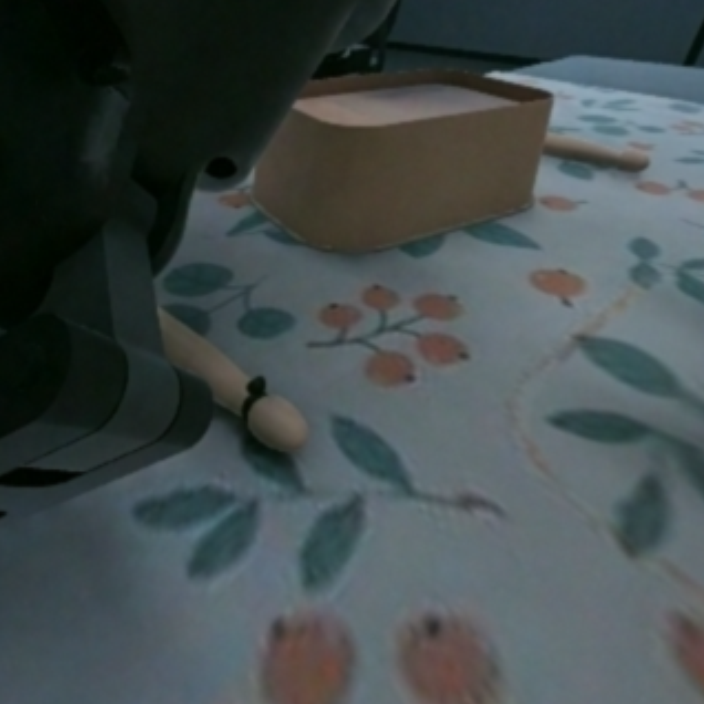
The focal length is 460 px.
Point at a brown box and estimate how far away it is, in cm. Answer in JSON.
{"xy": [328, 193], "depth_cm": 22.0}
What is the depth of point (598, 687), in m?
0.095
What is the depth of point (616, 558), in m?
0.115
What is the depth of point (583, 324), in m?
0.190
